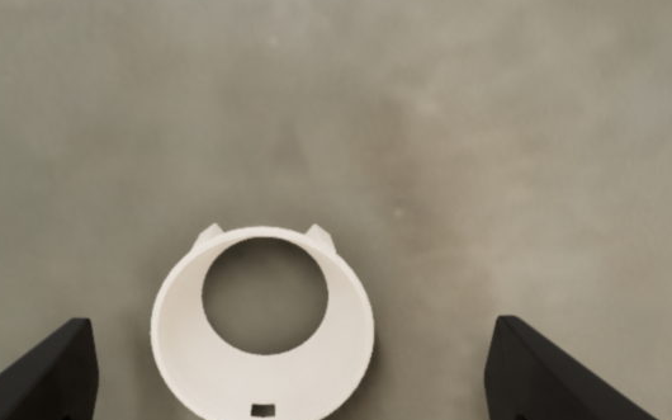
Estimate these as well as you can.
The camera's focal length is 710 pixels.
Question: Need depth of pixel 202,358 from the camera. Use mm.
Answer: Somewhere near 135 millimeters.

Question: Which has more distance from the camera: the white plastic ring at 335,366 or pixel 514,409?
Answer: The white plastic ring at 335,366 is more distant.

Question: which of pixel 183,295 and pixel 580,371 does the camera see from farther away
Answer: Pixel 183,295 is more distant.

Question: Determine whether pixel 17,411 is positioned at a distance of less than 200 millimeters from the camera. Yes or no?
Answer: Yes

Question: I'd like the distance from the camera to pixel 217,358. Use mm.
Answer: Looks like 138 millimeters.

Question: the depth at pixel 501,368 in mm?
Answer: Its depth is about 110 millimeters.

